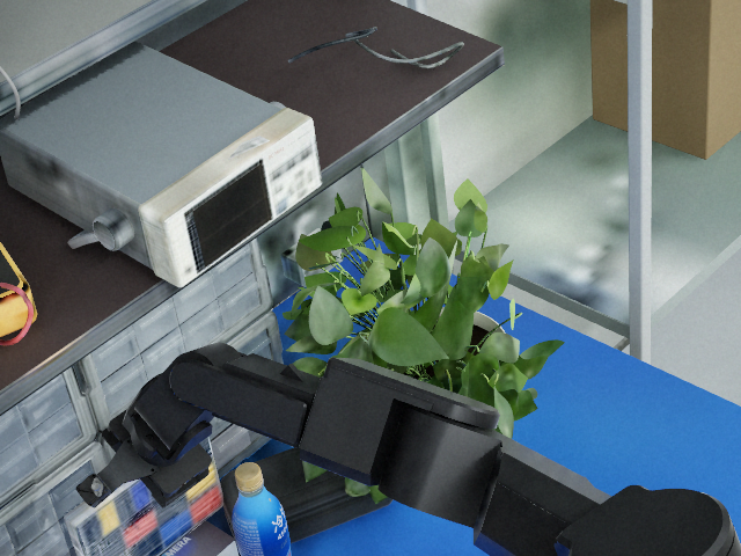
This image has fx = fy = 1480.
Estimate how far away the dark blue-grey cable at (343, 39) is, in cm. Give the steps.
Real size ≈ 10.1 cm
Edges: (292, 57), (377, 28)
Size in pixels = √((377 - 292)² + (57 - 28)²) = 90 px
Distance = focal length · real size / size in pixels = 1480 · 10.1 / 90 = 166.1 cm
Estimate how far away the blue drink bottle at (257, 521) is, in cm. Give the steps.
Real size ≈ 5.8 cm
Edges: (232, 526), (284, 516)
Size in pixels = √((284 - 232)² + (526 - 516)²) = 53 px
Distance = focal length · real size / size in pixels = 1480 · 5.8 / 53 = 162.0 cm
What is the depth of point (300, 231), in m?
2.140
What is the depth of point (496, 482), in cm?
123.7
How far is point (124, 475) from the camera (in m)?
1.546
